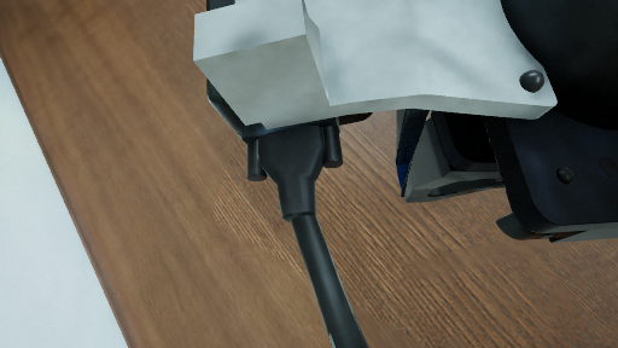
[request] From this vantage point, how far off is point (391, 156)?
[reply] About 30.7 centimetres.
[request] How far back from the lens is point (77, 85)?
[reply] About 43.7 centimetres from the camera.
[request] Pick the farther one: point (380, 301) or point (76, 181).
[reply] Looks like point (76, 181).
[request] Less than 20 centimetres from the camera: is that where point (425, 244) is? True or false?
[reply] false
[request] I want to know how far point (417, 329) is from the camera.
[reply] I'd estimate 26.1 centimetres.
